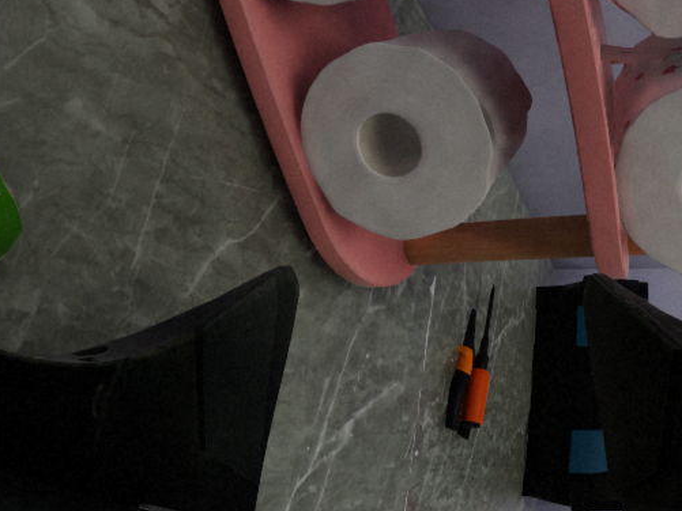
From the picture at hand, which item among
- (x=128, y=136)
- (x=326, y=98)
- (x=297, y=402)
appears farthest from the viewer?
(x=297, y=402)

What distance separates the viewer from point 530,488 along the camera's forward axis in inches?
28.79

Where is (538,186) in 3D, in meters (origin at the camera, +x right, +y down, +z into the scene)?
(0.324, -0.119, 0.787)

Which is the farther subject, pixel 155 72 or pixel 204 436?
pixel 155 72

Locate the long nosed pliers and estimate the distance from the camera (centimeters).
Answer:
[456, 393], 49.9 centimeters

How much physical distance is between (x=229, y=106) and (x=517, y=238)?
0.206 m

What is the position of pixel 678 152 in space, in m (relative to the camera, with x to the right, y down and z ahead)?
(0.145, -0.049, 0.183)

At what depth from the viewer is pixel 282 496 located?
286mm

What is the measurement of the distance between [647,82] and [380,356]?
0.929 ft

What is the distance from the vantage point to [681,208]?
197 mm

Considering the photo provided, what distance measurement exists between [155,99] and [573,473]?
2.545 feet

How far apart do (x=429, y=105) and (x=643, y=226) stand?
0.396ft

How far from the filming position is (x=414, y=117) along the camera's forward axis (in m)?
0.242

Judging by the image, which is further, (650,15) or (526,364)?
(526,364)

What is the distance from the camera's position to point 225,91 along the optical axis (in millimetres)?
275

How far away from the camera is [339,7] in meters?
0.321

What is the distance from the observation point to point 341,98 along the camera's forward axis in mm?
258

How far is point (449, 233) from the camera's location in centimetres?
36.0
